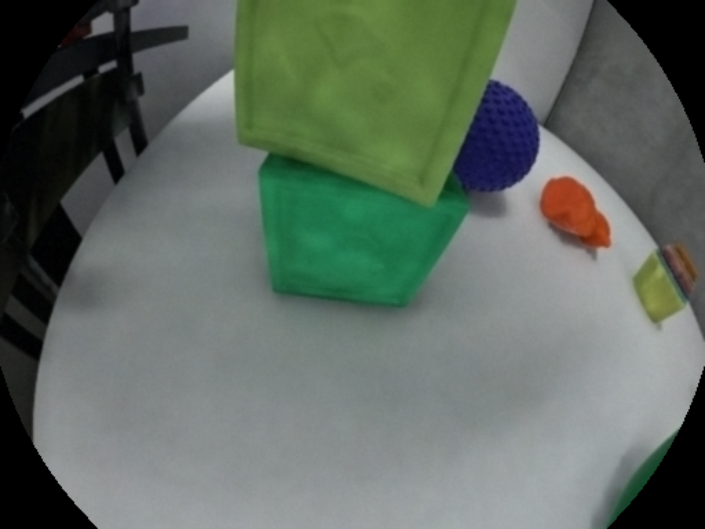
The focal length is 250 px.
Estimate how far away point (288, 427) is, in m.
0.066
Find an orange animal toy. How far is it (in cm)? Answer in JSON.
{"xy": [563, 196], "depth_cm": 16.2}
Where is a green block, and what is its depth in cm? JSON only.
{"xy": [386, 255], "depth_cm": 7.7}
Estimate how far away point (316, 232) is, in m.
0.070
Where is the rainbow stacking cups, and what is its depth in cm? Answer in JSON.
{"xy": [636, 284], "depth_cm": 15.8}
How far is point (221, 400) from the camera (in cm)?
6.6
